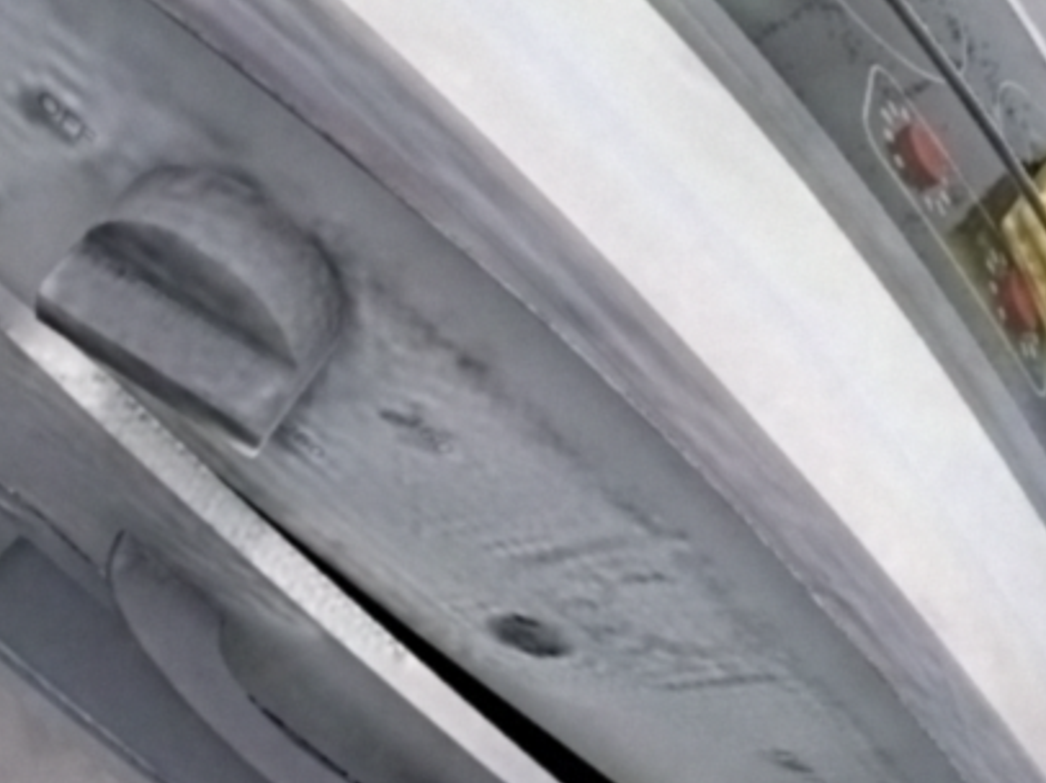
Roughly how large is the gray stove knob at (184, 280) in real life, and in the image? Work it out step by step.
True size ≈ 3.8 cm
Edge pixels: (95, 221), (318, 370)
Apparent size = √((318 - 95)² + (370 - 221)²) = 268 px
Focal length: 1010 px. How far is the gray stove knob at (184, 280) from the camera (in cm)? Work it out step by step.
Depth = focal length · true size / apparent size = 1010 · 3.8 / 268 = 14.3 cm
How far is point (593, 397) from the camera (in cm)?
13.5
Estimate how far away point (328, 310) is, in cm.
13.9
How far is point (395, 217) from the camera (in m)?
0.124
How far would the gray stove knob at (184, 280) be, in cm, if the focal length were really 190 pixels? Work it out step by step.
Depth = focal length · true size / apparent size = 190 · 3.8 / 268 = 2.7 cm
